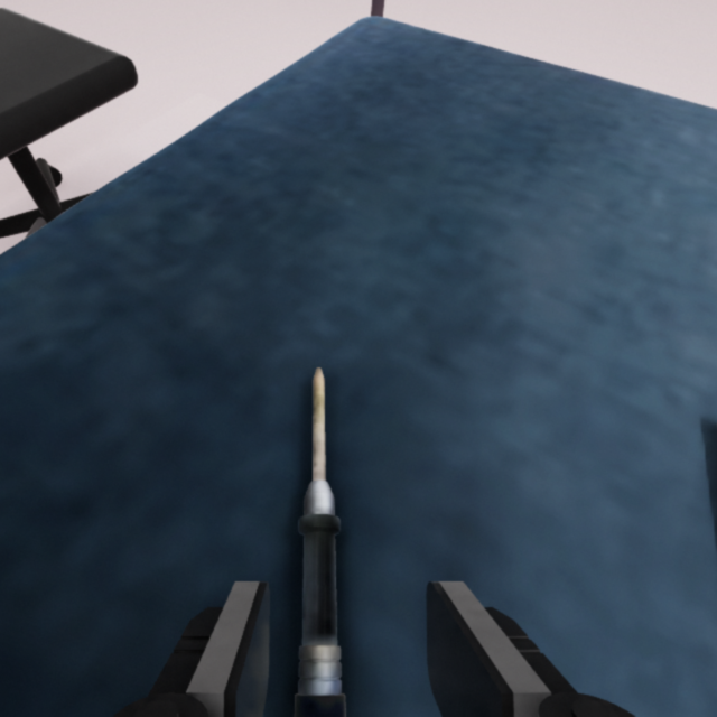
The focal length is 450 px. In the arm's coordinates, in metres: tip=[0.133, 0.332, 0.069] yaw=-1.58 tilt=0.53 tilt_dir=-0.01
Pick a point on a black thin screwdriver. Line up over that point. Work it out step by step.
Black thin screwdriver: pixel (327, 689)
Spot straight below the gripper: (339, 649)
Gap right in the image ~ -0.004 m
Gap up in the image ~ -0.008 m
Image right, in the arm's axes = (cos(yaw), sin(yaw)) = (cos(-1.58), sin(-1.58)) = (-0.009, -1.000)
Image up, in the arm's axes = (-sin(yaw), cos(yaw)) = (1.000, -0.009)
Move = gap right * image right + gap up * image up = -0.004 * (-0.009, -1.000) + (-0.008) * (1.000, -0.009) = (-0.008, 0.004) m
Goal = tip + move = (0.133, 0.332) + (-0.008, 0.004) = (0.125, 0.336) m
Distance to move = sqrt((-0.008)**2 + 0.004**2) = 0.009 m
Lined up before the move (within 0.02 m)? 0.009 < 0.02, so yes
